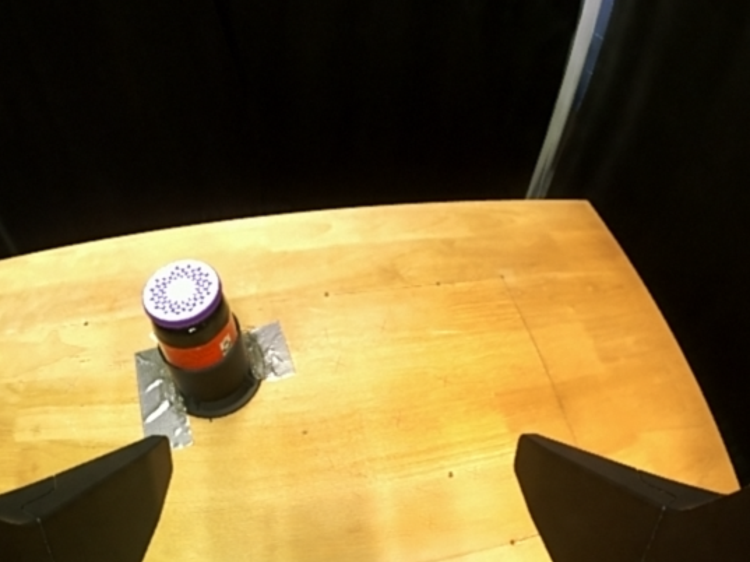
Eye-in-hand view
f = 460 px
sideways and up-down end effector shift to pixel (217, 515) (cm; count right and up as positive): -9.5, -19.4
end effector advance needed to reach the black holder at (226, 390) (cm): 30.6
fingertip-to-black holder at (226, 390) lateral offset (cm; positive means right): -9.3
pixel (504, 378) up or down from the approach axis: down
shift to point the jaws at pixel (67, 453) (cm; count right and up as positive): -26.1, -16.4
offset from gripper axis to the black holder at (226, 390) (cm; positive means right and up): -9.3, -10.1
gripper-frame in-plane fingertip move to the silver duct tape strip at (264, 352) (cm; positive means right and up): -6.2, -8.0
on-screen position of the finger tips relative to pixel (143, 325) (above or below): below
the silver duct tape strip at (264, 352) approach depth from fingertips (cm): 36.2
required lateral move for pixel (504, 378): right
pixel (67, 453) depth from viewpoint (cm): 41.5
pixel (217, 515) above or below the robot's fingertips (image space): below
